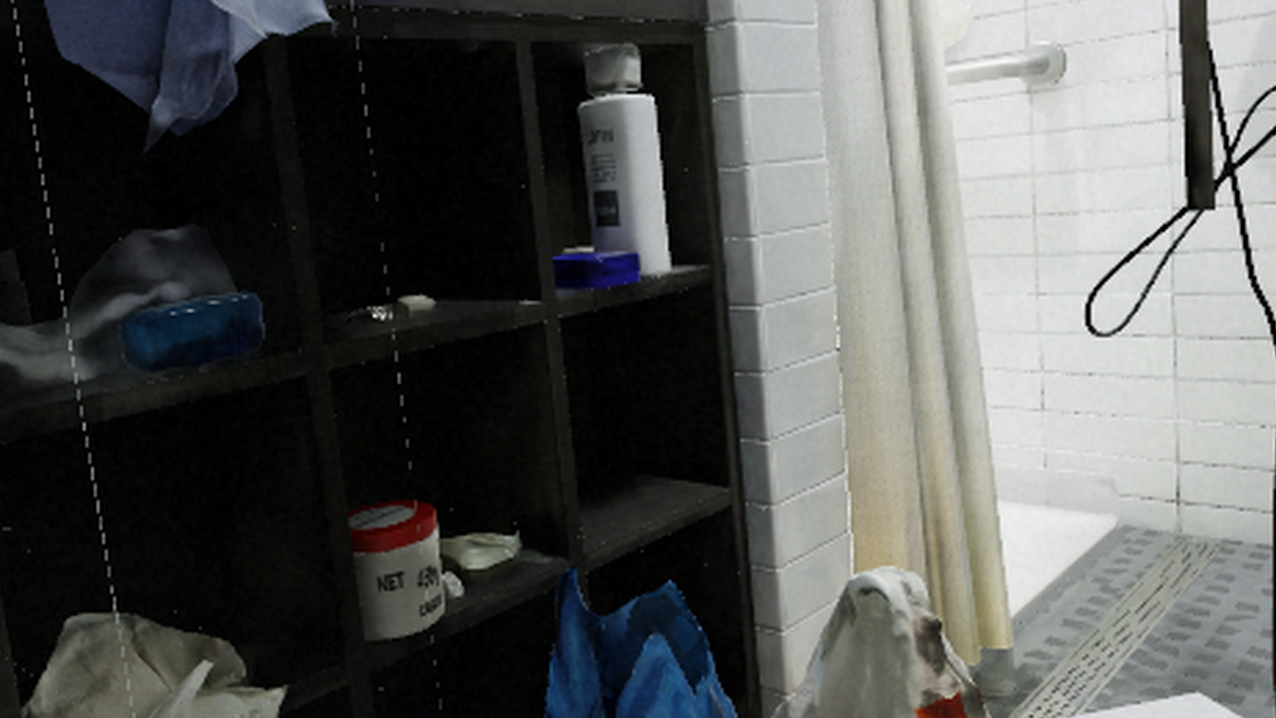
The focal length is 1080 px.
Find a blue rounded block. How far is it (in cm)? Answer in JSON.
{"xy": [236, 316], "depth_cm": 78.9}
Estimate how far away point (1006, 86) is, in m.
2.008
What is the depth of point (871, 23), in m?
1.247
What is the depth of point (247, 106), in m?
0.818
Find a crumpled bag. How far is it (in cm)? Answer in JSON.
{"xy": [172, 708], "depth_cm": 72.9}
